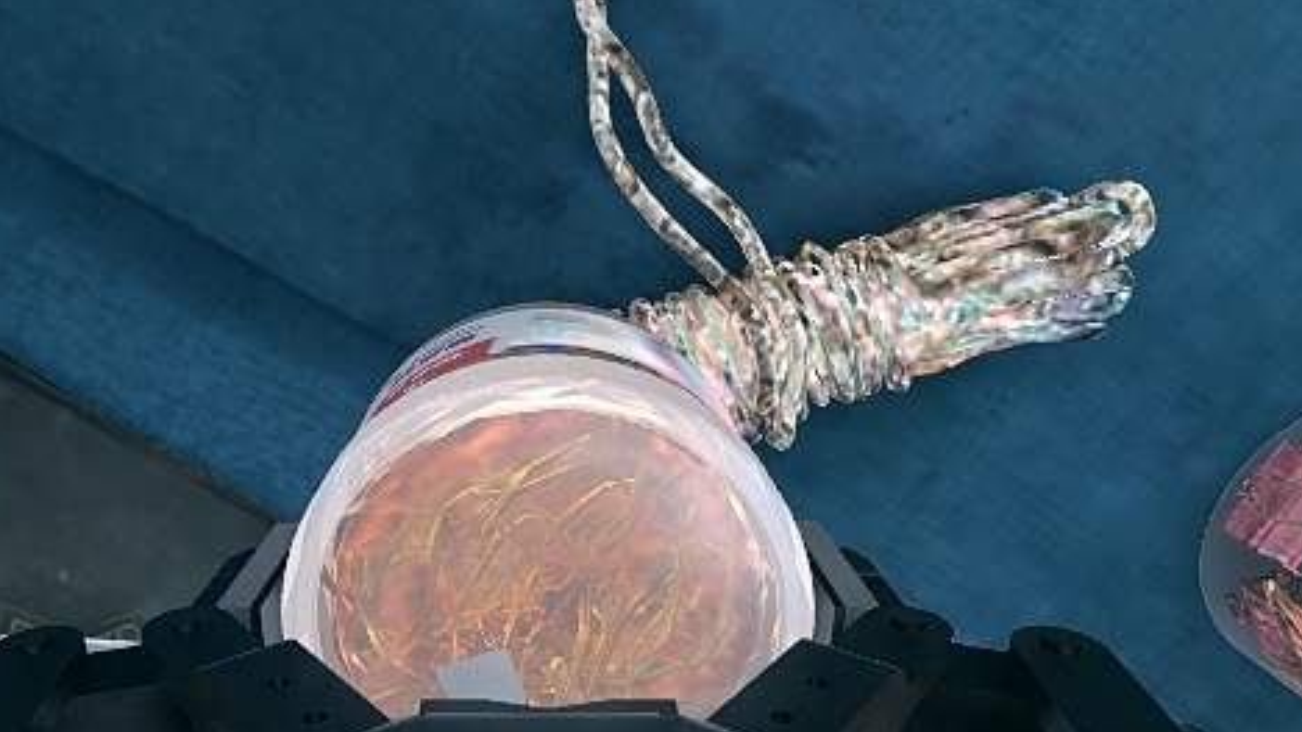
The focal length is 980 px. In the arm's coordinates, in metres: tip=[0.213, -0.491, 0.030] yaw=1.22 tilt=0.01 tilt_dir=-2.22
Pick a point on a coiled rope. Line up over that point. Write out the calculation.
Coiled rope: at (755, 352)
Spot straight below the gripper: (548, 501)
Gap right in the picture: about 0.052 m
Gap up in the picture: about 0.023 m
Picture right, in the arm's axes = (cos(yaw), sin(yaw)) = (cos(1.22), sin(1.22)) = (0.344, 0.939)
Picture up, in the arm's axes = (-sin(yaw), cos(yaw)) = (-0.939, 0.344)
Move = gap right * picture right + gap up * picture up = 0.052 * (0.344, 0.939) + 0.023 * (-0.939, 0.344) = (-0.004, 0.057) m
Goal = tip + move = (0.213, -0.491) + (-0.004, 0.057) = (0.209, -0.434) m
Distance to move = sqrt((-0.004)^2 + 0.057^2) = 0.057 m
Lined up before moving (within 0.02 m)? 0.057 >= 0.02, so no
